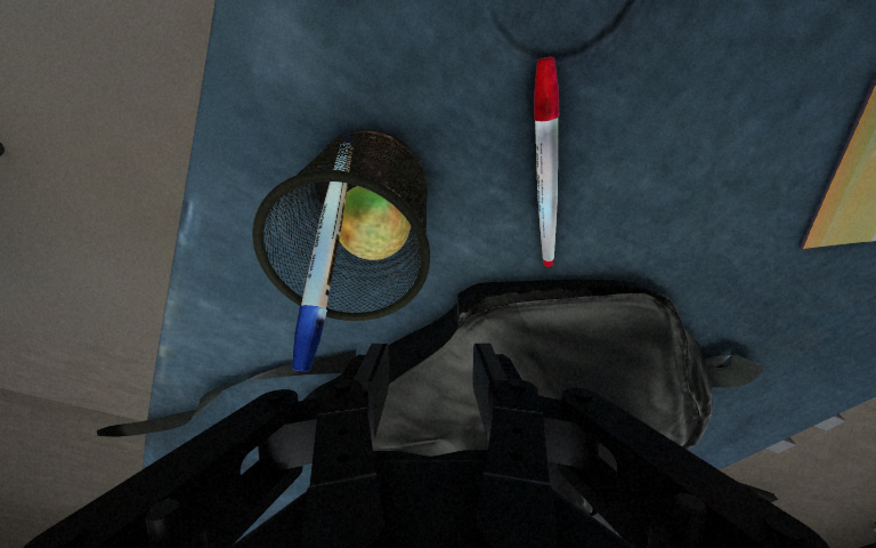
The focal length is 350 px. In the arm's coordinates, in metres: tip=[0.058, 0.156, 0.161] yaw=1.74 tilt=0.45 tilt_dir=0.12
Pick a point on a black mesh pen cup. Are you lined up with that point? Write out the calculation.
Black mesh pen cup: at (399, 172)
Spot straight below the gripper: (435, 215)
Gap right in the image ≈ -0.019 m
Gap up in the image ≈ 0.053 m
Image right, in the arm's axes = (cos(yaw), sin(yaw)) = (cos(1.74), sin(1.74)) = (-0.168, 0.986)
Image up, in the arm's axes = (-sin(yaw), cos(yaw)) = (-0.986, -0.168)
Move = gap right × image right + gap up × image up = -0.019 × (-0.168, 0.986) + 0.053 × (-0.986, -0.168) = (-0.049, -0.028) m
Goal = tip + move = (0.058, 0.156) + (-0.049, -0.028) = (0.009, 0.128) m
Length of the move = √((-0.049)² + (-0.028)²) = 0.056 m
Lined up (within 0.02 m)? 0.056 ≥ 0.02, so no
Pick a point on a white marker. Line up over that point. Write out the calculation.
White marker: at (546, 226)
Spot straight below the gripper: (435, 215)
Gap right in the image ≈ 0.082 m
Gap up in the image ≈ -0.002 m
Image right, in the arm's axes = (cos(yaw), sin(yaw)) = (cos(1.74), sin(1.74)) = (-0.168, 0.986)
Image up, in the arm's axes = (-sin(yaw), cos(yaw)) = (-0.986, -0.168)
Move = gap right × image right + gap up × image up = 0.082 × (-0.168, 0.986) + (-0.002) × (-0.986, -0.168) = (-0.012, 0.081) m
Goal = tip + move = (0.058, 0.156) + (-0.012, 0.081) = (0.046, 0.237) m
Length of the move = √((-0.012)² + 0.081²) = 0.082 m
Lined up before the move (within 0.02 m)? 0.082 ≥ 0.02, so no
